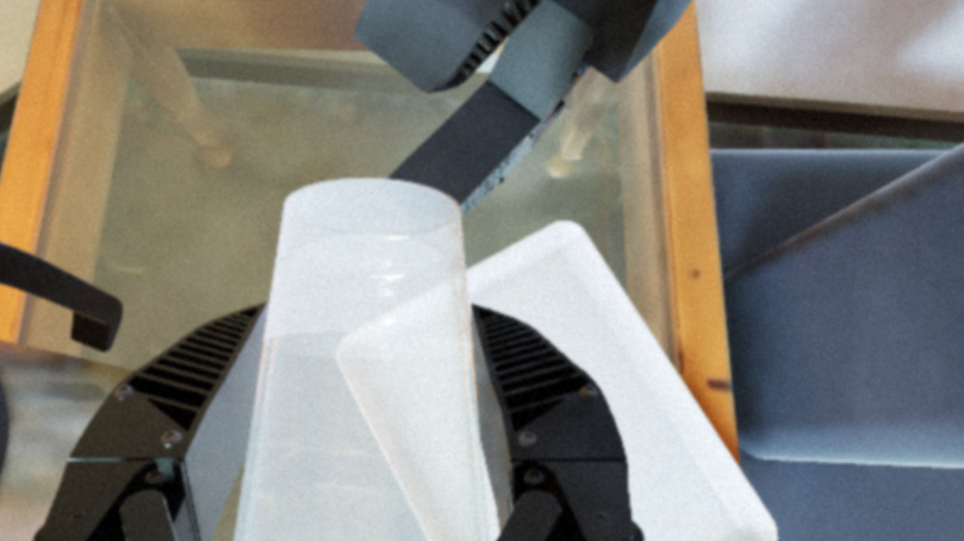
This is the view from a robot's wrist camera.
Along the gripper's forward direction, how far do the fingertips have left to the steel pitcher at [43, 399]? A rough figure will do.
8 cm.

Looking at the gripper, is the steel pitcher at [43, 399] off to its left or its right?
Left.

To aim straight at the steel pitcher at [43, 399], how far up or down in the gripper's own frame should the gripper travel? A rough figure will do.
Down by 8 cm.

